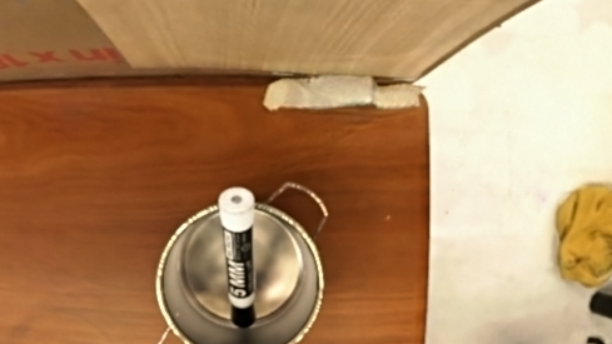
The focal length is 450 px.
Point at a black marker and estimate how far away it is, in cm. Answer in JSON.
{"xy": [237, 267], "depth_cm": 25.7}
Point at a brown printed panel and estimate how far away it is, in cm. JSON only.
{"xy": [169, 4], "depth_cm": 21.1}
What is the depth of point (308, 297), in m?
0.28
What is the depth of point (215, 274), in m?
0.32
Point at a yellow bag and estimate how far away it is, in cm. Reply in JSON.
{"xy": [591, 247], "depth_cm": 104.7}
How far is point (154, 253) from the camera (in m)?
0.31
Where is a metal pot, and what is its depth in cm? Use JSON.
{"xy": [192, 307], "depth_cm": 30.3}
